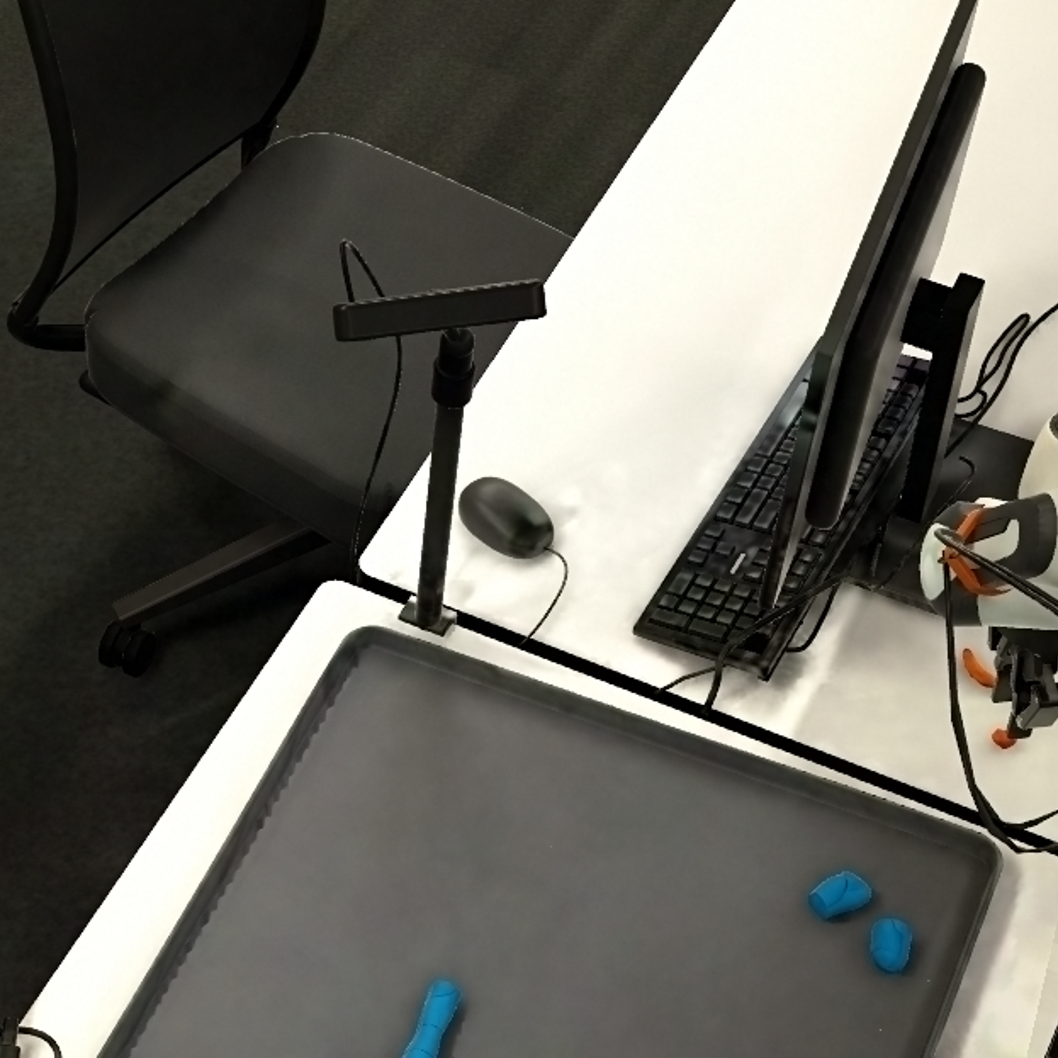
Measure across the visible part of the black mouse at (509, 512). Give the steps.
True span ≈ 6.4 cm
Endpoints: (487, 546), (524, 491)
Span in the image = sqrt((524 - 487)^2 + (546 - 491)^2) = 66 px
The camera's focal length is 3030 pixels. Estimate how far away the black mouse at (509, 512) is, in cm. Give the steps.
Depth = focal length * true span / span in the image = 3030 * 6.4 / 66 = 293.8 cm
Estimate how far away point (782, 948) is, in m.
2.55
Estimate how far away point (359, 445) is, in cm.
330.0
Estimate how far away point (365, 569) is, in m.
2.85
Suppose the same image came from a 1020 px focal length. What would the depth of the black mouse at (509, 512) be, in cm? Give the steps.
Depth = focal length * true span / span in the image = 1020 * 6.4 / 66 = 98.9 cm
